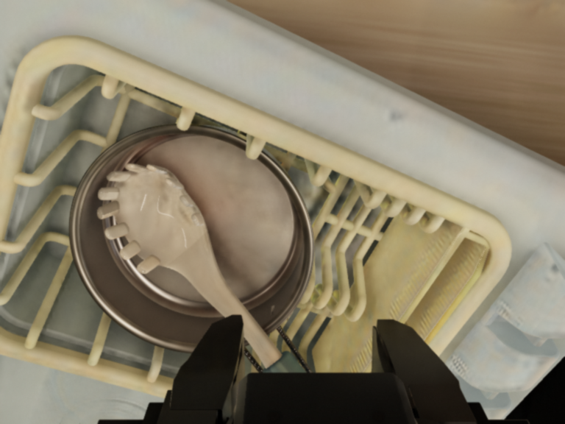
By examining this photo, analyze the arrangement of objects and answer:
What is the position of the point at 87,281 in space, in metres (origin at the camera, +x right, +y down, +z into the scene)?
(-0.081, 0.029, 0.232)

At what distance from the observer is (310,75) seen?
0.181m

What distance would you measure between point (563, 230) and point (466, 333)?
5.9cm

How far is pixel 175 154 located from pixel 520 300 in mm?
153

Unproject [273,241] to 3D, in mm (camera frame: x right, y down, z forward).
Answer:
(-4, 13, 250)

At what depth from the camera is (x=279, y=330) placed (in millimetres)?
235

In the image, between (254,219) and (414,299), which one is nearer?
(414,299)

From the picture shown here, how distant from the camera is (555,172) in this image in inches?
7.98

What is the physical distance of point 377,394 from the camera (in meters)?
0.091

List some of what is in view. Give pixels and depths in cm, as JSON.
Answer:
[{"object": "yellow basket", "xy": [421, 257], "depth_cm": 22.3}, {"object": "pasta fork", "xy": [178, 246], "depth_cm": 23.9}]

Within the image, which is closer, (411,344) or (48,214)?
(411,344)

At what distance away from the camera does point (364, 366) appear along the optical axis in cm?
23.9

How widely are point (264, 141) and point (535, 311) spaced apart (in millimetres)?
124

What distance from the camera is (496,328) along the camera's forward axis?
231 millimetres

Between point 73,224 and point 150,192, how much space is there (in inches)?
1.36

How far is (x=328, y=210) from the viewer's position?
245 mm

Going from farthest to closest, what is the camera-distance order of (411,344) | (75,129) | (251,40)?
(75,129) → (251,40) → (411,344)

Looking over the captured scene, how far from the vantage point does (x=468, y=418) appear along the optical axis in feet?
0.385
